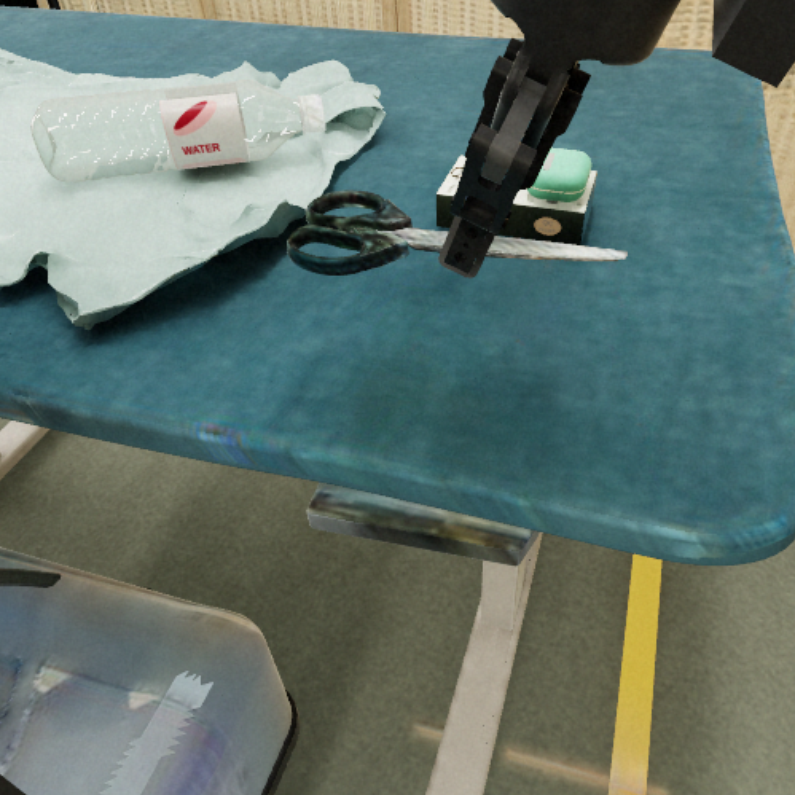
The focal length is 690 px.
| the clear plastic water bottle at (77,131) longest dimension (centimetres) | 20.9 |
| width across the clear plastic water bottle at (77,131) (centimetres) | 6.5 |
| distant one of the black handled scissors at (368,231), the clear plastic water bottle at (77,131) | clear plastic water bottle |
